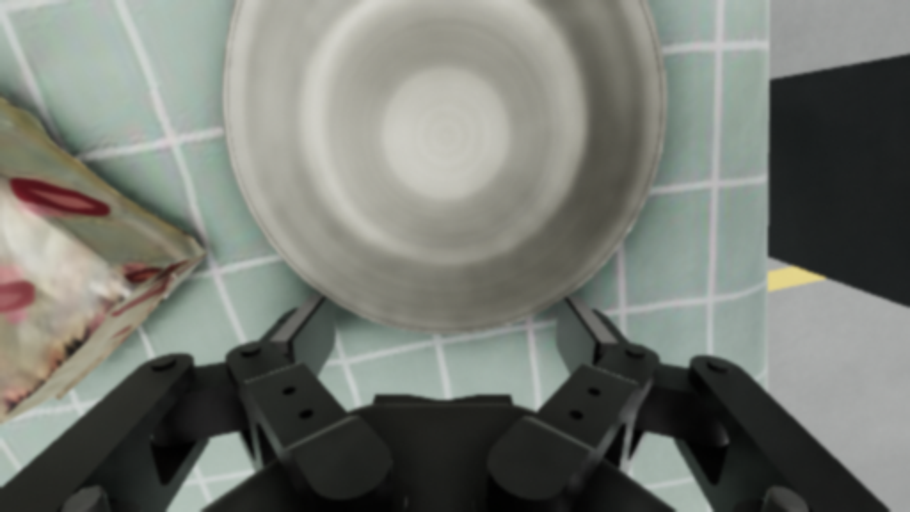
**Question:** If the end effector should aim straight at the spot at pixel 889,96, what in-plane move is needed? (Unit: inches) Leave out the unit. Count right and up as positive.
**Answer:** [+9.8, +3.5]

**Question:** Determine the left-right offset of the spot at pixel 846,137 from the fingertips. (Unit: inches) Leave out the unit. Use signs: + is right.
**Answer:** +10.0

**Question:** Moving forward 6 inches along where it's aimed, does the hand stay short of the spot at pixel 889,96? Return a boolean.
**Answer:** false

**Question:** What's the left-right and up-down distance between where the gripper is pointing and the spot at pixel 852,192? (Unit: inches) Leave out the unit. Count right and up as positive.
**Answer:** [+10.2, +1.3]

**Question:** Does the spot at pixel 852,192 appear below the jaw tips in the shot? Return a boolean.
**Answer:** false

